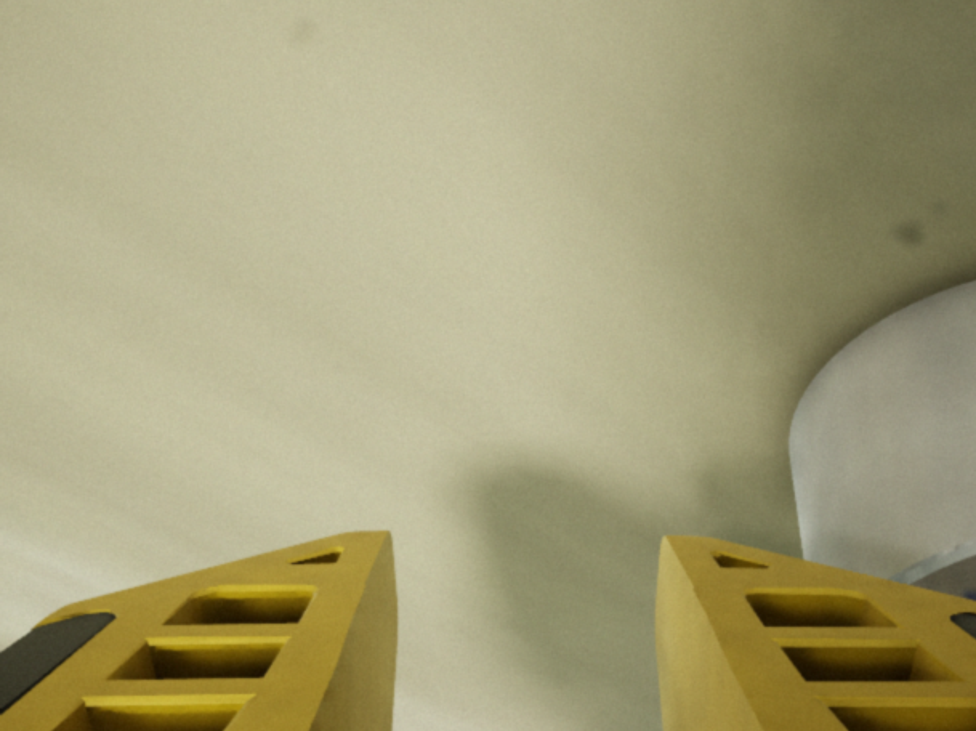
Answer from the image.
Question: For this image, determine the depth of pixel (28, 579).
Options: 27cm | 82cm | 47cm
Answer: 27cm

Question: Determine whether the gripper is lined up with pixel (568, 515) to a tolerance of 2.6cm.
Options: Yes | No
Answer: No

Question: please estimate depth for pixel (568, 515)
Options: 23cm | 48cm
Answer: 23cm

Question: How far do the fingertips need to slide left or right to match up with pixel (28, 579)?
Options: left 13cm | right 13cm
Answer: left 13cm

